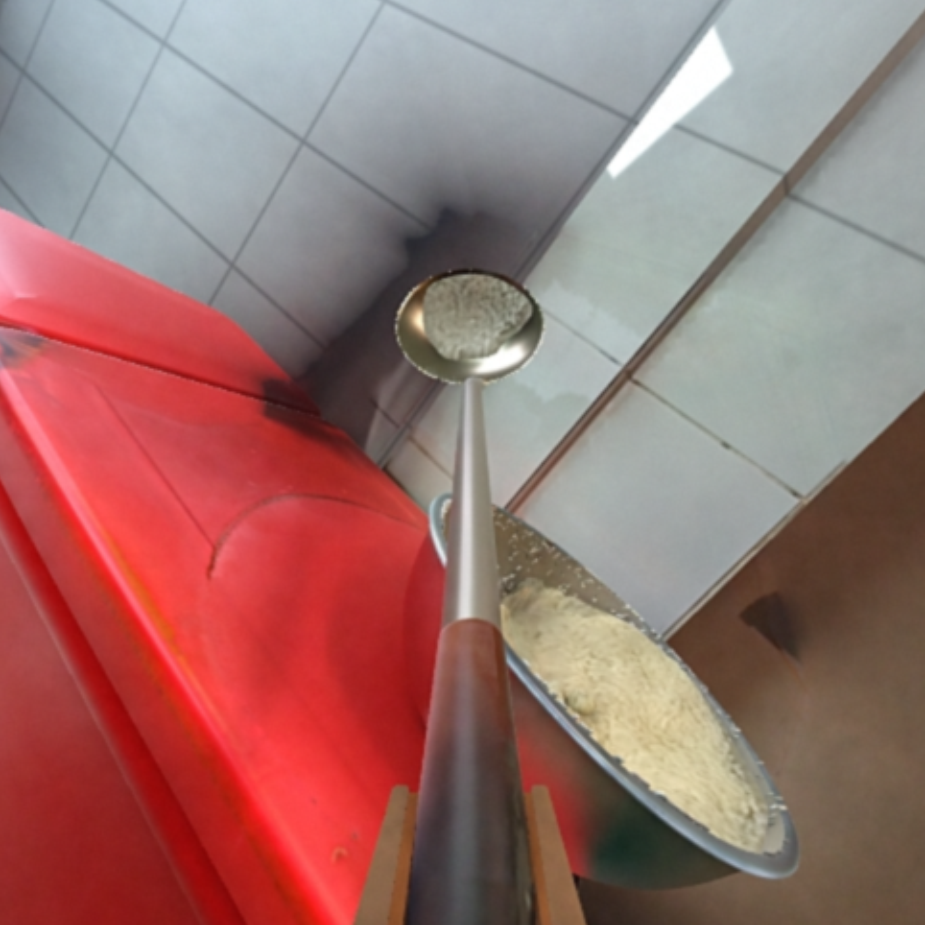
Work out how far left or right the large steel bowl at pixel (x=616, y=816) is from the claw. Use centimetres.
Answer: right 7cm
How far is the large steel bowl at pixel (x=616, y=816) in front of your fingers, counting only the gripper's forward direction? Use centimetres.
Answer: 8cm
